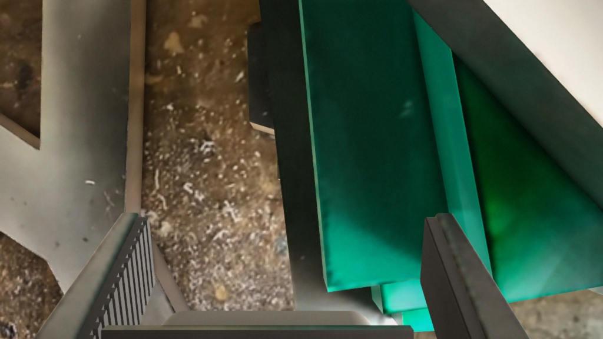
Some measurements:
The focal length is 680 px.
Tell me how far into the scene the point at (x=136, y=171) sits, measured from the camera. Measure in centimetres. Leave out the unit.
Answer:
57.5
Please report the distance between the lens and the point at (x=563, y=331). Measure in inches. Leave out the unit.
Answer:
23.2
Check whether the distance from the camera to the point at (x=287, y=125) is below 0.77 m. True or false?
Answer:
True.
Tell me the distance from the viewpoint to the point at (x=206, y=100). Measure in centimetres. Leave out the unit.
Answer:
59.7
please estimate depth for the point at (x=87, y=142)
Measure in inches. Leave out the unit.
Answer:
21.4
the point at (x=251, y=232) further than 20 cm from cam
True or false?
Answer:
True.
